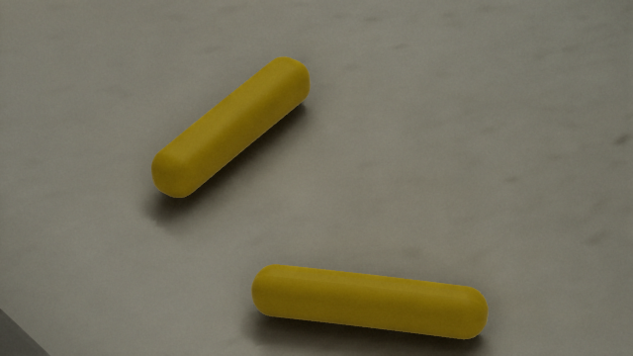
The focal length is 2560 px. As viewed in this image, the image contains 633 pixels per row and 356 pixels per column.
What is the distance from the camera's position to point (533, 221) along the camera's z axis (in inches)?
23.15

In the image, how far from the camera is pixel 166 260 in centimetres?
58.6

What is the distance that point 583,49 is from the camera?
2.082 feet

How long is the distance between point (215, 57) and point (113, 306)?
9.1 centimetres

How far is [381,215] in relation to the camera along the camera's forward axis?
1.945 ft

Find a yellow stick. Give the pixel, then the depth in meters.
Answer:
(441, 300), 0.552 meters

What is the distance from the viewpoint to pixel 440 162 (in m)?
0.606

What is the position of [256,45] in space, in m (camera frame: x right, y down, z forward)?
(-0.015, -0.033, 0.644)

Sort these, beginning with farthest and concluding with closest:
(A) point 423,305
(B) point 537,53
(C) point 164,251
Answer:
(B) point 537,53 → (C) point 164,251 → (A) point 423,305

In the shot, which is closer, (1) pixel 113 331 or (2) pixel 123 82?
(1) pixel 113 331

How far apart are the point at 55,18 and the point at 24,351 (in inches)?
9.77

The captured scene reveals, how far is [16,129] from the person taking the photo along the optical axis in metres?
0.625

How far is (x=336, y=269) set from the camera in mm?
580

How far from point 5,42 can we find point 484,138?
0.129m

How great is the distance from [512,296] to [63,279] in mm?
102

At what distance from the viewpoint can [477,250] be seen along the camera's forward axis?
22.90 inches

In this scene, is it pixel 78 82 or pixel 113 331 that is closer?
pixel 113 331

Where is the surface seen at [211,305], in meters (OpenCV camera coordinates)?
(-0.024, 0.028, 0.574)
